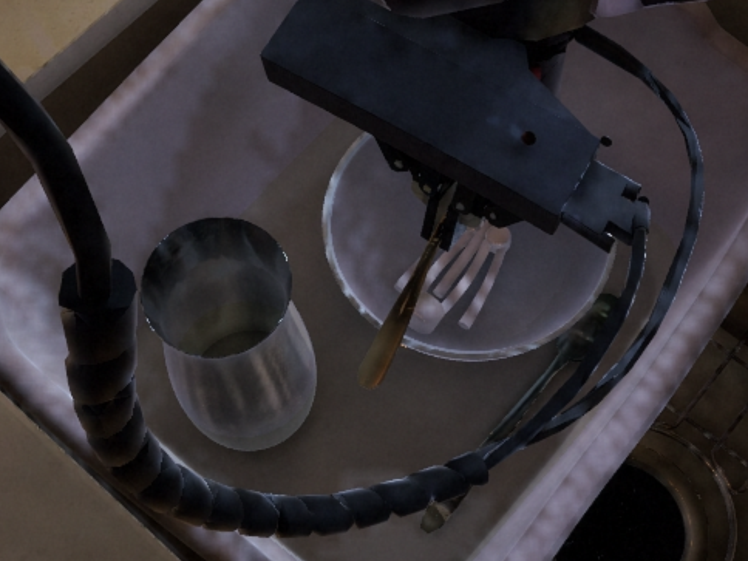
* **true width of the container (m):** 0.072
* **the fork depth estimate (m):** 0.599
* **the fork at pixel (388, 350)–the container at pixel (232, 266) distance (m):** 0.101
